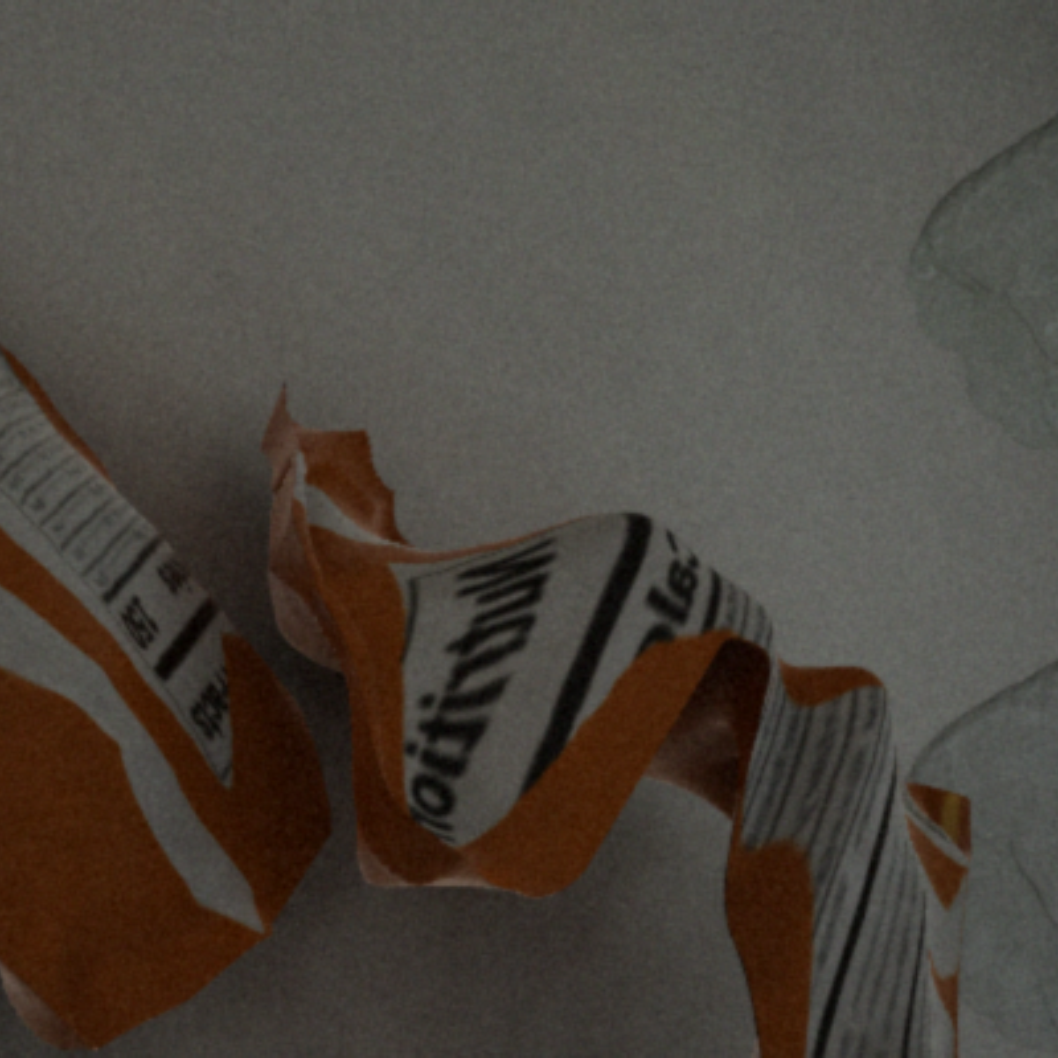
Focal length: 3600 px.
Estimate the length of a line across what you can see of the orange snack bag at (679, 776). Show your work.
Actual span ≈ 11.7 cm
Endpoints: (270, 591), (964, 906)
Span in the image = √((964 − 270)² + (906 − 591)²) = 762 px
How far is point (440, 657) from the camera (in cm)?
47.4
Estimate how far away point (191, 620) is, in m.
0.489
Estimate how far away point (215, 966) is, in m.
0.436
